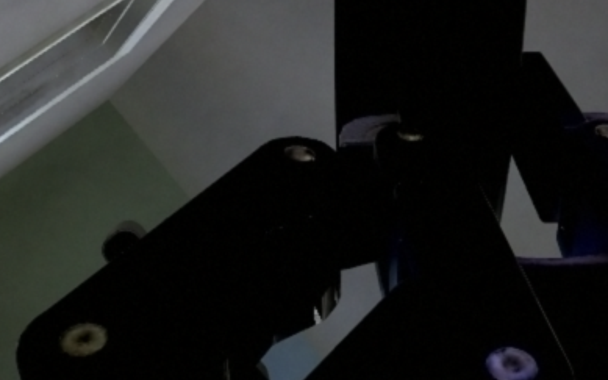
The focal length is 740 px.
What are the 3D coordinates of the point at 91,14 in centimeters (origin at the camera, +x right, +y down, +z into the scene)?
(-31.6, -26.2, 110.1)

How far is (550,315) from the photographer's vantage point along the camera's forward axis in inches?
3.53

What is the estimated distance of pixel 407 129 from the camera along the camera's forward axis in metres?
0.125

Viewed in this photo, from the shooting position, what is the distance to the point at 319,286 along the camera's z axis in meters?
0.125

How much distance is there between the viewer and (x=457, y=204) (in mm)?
98

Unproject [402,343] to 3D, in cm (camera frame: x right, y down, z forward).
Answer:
(1.1, 1.7, 8.7)

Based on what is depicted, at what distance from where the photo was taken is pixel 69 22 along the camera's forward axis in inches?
42.77

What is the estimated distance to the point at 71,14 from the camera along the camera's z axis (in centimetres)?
103.9

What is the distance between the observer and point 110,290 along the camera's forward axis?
9.2 cm

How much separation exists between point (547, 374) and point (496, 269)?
16mm

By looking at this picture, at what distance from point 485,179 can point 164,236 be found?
8.2 cm

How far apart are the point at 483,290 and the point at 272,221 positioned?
0.037m

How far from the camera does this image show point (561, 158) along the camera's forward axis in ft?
0.439

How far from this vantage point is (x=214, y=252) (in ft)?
0.327

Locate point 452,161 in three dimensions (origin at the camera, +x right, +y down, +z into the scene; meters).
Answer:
(0.024, -0.005, 0.117)
